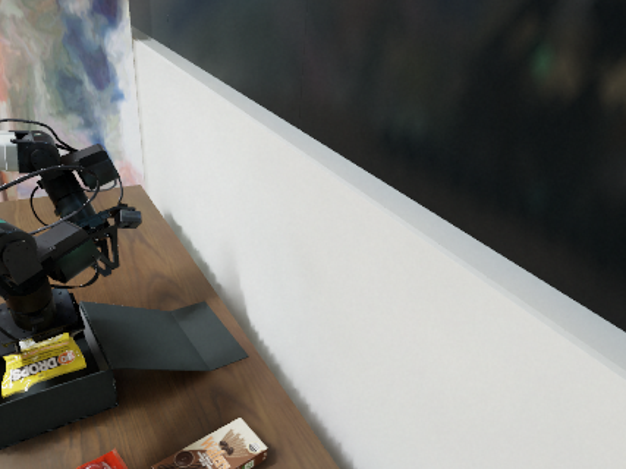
distance camera the spot at (x=37, y=200)
4.8 feet
When you look at this picture and think about how far things are from the camera, which would you say is nearer, the spot at (x=428, y=277) or the spot at (x=615, y=386)?
the spot at (x=615, y=386)
Say which is more distant from the camera: the spot at (x=200, y=226) or the spot at (x=343, y=280).
the spot at (x=200, y=226)
At what distance from the camera does the spot at (x=167, y=107) appear?
4.7 feet
Depth reading at the spot at (x=74, y=142)?
5.5 feet
